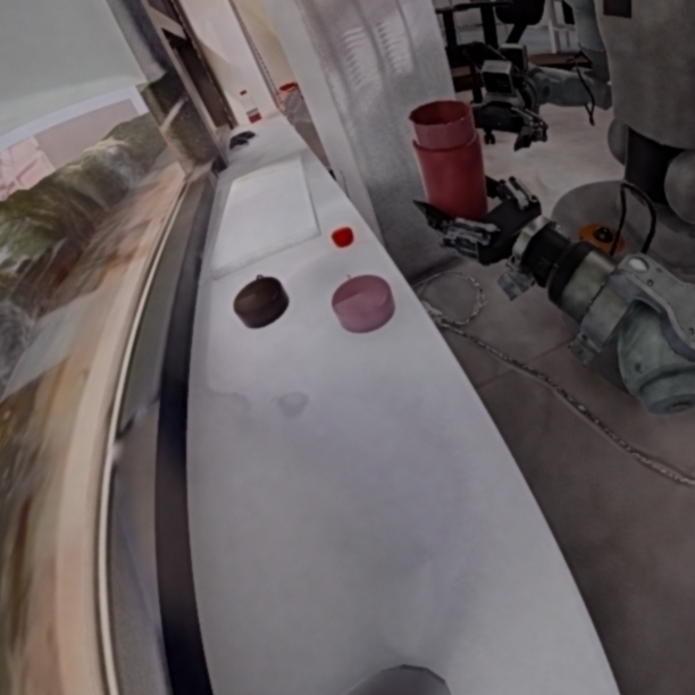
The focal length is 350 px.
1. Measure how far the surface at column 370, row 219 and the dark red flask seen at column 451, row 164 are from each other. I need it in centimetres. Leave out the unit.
57
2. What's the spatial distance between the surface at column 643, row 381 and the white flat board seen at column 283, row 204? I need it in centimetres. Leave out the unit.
61
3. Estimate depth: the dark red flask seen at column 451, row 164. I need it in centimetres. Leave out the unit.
28
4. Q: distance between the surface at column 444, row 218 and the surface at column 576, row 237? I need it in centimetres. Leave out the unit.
42
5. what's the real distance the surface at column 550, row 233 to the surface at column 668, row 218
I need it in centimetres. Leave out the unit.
41
